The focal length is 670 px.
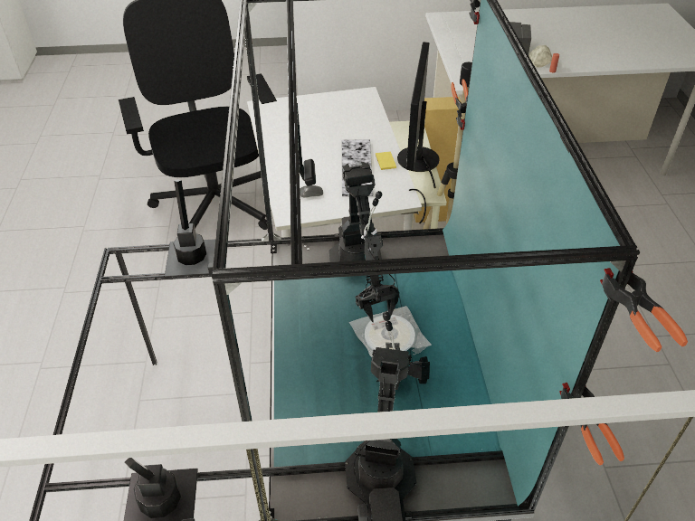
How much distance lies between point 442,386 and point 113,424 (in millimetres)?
1581

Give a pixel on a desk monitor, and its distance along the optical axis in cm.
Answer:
[407, 162], 287.9 cm

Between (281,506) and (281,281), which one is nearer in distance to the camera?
(281,506)

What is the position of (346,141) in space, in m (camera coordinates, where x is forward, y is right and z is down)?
(3.271, -0.007, -0.580)

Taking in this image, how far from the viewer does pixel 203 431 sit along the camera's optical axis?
3.567ft

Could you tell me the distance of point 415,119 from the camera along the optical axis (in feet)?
8.95

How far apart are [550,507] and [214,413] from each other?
148.1cm

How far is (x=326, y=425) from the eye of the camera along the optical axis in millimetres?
1093

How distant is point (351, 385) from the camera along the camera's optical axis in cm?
223.7

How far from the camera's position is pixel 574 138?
4.836 ft

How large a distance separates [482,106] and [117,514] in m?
2.10

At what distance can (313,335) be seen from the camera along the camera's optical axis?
94.31 inches

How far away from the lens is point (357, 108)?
352.1cm

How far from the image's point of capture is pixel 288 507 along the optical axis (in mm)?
1933

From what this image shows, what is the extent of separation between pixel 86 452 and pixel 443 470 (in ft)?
4.03

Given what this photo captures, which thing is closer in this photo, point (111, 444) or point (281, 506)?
point (111, 444)

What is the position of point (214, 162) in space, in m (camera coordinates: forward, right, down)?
(3.558, -0.708, -0.521)

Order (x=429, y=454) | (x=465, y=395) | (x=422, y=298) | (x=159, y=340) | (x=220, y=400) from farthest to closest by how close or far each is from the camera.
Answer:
(x=159, y=340), (x=220, y=400), (x=422, y=298), (x=465, y=395), (x=429, y=454)
